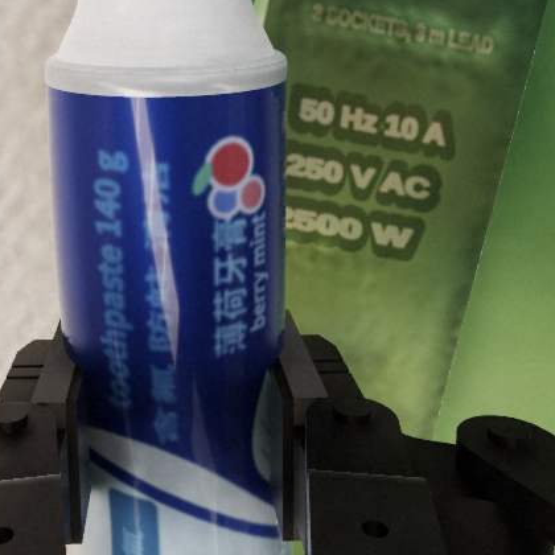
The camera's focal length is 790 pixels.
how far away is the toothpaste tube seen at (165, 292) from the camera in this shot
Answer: 114 millimetres
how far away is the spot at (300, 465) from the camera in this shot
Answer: 117 millimetres
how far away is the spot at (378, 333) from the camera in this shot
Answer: 206 millimetres
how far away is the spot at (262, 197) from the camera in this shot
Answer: 116 millimetres
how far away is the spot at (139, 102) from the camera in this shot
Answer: 103 millimetres
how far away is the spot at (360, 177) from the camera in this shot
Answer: 190 millimetres
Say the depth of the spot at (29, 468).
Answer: 97 millimetres
